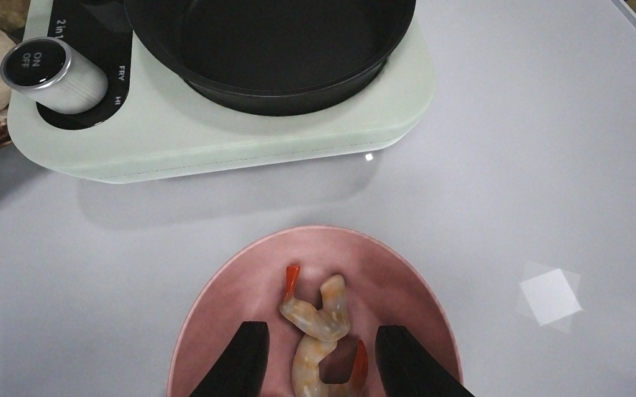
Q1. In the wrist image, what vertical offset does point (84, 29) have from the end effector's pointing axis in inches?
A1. up by 6.9 in

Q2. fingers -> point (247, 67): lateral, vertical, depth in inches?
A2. left by 2.0 in; up by 6.2 in; forward by 2.2 in

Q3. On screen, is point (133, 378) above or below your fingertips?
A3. below

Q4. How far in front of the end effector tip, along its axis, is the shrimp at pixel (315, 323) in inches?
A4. 0.6 in

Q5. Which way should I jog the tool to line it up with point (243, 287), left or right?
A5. left

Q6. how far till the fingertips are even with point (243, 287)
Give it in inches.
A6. 0.7 in

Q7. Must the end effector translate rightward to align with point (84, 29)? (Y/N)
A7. N

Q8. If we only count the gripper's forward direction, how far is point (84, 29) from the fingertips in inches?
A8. 1.9 in

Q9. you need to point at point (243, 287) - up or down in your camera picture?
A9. up

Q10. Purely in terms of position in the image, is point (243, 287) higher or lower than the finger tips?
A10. higher

